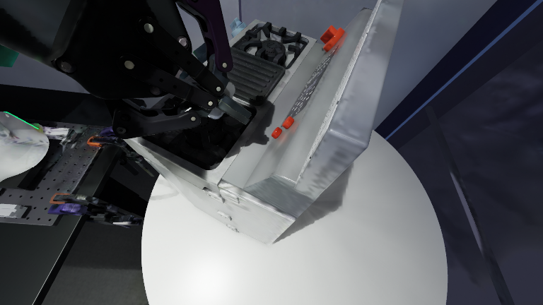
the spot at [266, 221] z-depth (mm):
275
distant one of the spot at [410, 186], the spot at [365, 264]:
spot at [410, 186]
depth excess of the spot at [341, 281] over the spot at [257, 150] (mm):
249
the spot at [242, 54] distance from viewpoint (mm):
349
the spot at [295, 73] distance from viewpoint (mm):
341
